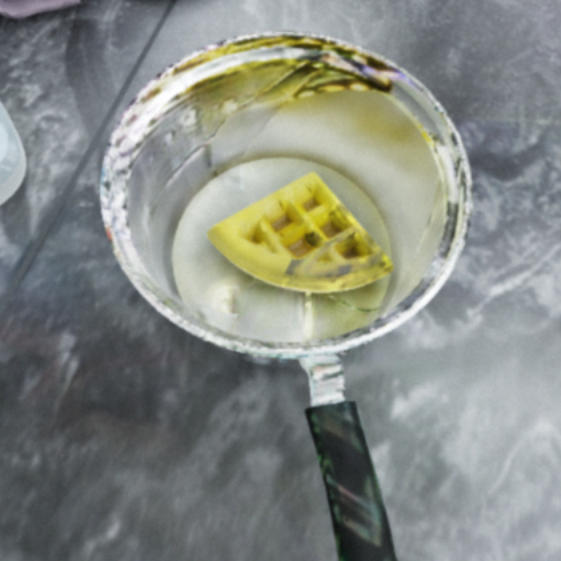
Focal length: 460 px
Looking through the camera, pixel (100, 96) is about 0.365 metres away.
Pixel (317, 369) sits 0.202 metres from the camera.
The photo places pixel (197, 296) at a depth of 0.305 metres.
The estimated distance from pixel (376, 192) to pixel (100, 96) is 0.225 metres.
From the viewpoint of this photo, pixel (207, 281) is 0.309 metres away.
